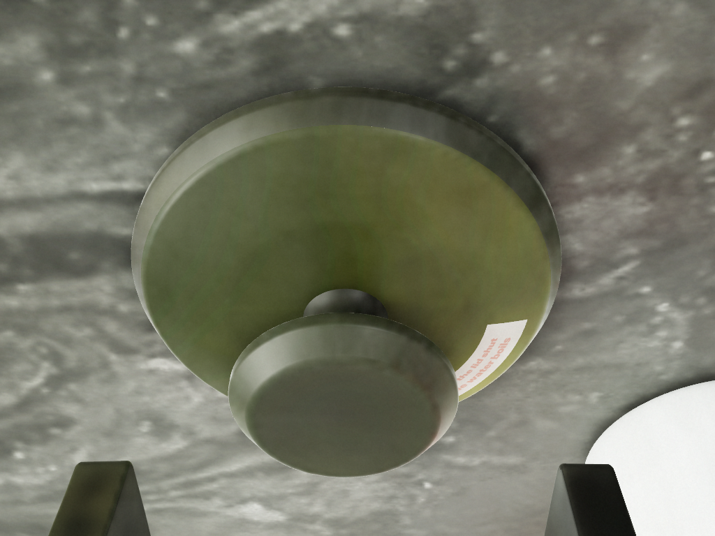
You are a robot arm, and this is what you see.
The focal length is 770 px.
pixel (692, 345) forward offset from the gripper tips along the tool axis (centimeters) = 6.2
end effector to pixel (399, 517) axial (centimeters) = 7.2
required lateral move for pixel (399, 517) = right
